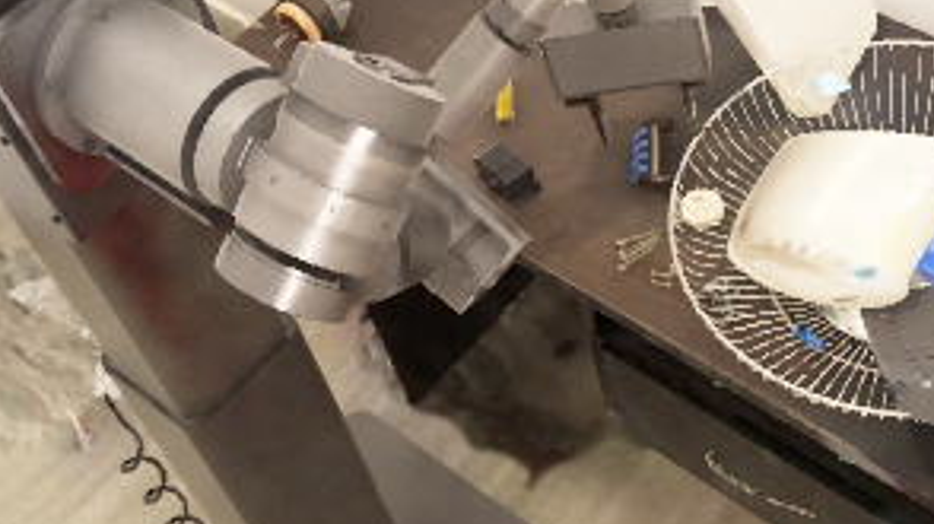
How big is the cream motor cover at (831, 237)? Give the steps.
Real size ≈ 18.0 cm
Edges: (795, 298), (895, 133)
Apparent size = √((895 - 795)² + (298 - 133)²) = 193 px
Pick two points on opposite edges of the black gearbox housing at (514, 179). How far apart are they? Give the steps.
Real size ≈ 7.0 cm
Edges: (480, 152), (533, 195)
Apparent size = √((533 - 480)² + (195 - 152)²) = 68 px
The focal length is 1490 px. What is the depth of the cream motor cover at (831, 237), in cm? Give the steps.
Distance from the camera = focal length · real size / apparent size = 1490 · 18.0 / 193 = 139.0 cm
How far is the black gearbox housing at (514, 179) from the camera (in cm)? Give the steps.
Distance from the camera = focal length · real size / apparent size = 1490 · 7.0 / 68 = 153.4 cm
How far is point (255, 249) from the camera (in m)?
0.926
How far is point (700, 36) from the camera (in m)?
1.366
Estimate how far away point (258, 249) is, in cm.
92.9
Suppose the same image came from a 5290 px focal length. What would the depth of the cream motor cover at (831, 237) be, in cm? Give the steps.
Distance from the camera = focal length · real size / apparent size = 5290 · 18.0 / 193 = 493.4 cm
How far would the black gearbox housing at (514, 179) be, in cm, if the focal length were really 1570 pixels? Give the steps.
Distance from the camera = focal length · real size / apparent size = 1570 · 7.0 / 68 = 161.6 cm
